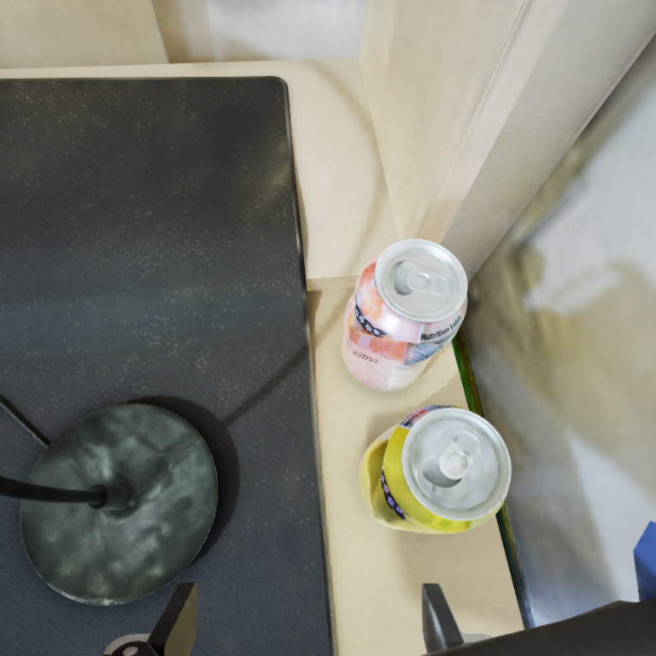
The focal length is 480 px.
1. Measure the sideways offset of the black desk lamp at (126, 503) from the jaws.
4.7 inches to the left
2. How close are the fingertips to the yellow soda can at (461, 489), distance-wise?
5.5 inches
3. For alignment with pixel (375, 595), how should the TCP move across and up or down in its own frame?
1.5 inches to the right, 2.8 inches down
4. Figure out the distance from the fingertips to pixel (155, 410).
7.1 inches
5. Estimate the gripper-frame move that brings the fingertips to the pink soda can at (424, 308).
2.4 inches to the right, 4.6 inches up, 2.8 inches forward
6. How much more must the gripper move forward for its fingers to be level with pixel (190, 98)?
9.4 inches
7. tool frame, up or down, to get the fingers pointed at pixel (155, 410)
up
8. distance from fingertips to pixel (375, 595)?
5.7 inches
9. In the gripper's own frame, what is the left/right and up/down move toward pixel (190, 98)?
4.6 inches to the left, 12.4 inches up
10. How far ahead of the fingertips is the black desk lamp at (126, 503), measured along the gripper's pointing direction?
4.1 inches
